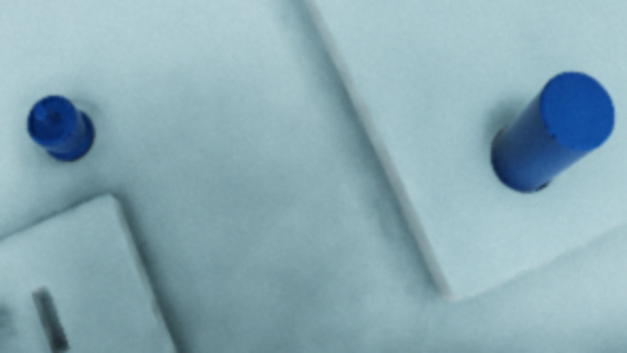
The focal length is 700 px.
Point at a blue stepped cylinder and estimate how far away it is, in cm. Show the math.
Pixel: (60, 141)
Opposite edges: (43, 148), (78, 108)
Apparent size = √((78 - 43)² + (148 - 108)²) = 53 px
Real size ≈ 1.3 cm
Depth = focal length × real size / apparent size = 700 × 1.3 / 53 = 17.2 cm
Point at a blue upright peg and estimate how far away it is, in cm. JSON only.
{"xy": [587, 118], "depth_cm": 12.3}
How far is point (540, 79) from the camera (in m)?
0.16
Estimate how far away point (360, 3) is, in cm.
16.9
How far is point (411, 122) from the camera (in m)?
0.16
